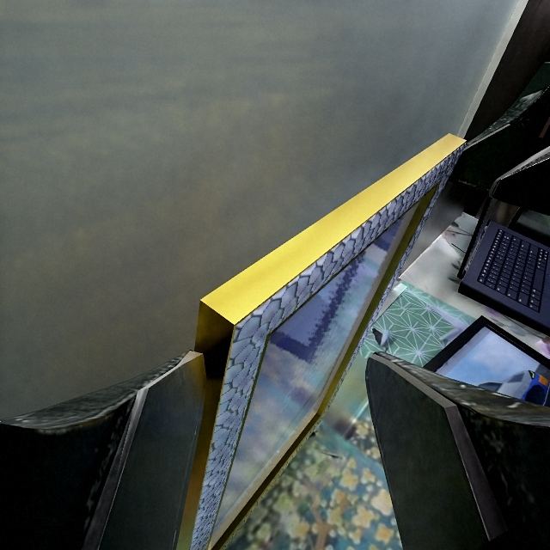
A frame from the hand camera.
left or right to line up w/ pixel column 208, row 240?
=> left
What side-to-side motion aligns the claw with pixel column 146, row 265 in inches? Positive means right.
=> -2.8
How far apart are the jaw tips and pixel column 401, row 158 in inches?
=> 16.2
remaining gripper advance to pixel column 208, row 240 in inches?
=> 4.9
